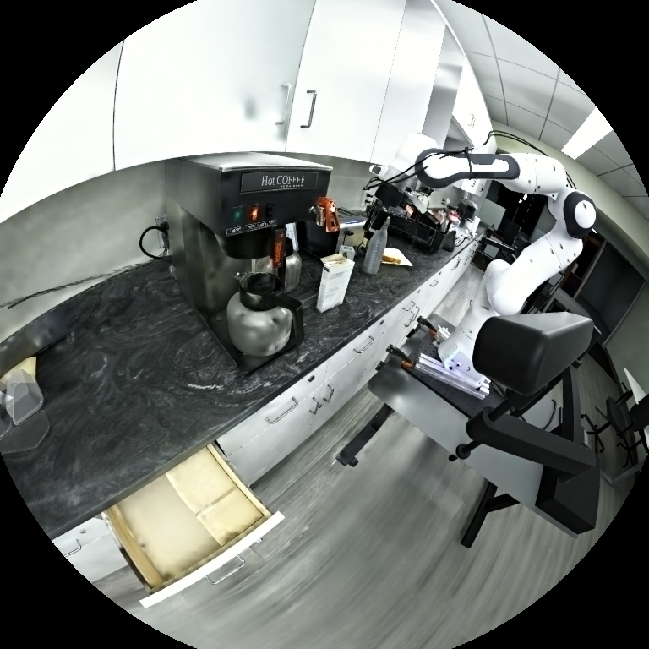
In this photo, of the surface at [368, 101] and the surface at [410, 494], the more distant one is the surface at [410, 494].
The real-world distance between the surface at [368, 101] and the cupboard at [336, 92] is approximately 15.6 cm.
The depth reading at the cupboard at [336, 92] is 44.3 cm.
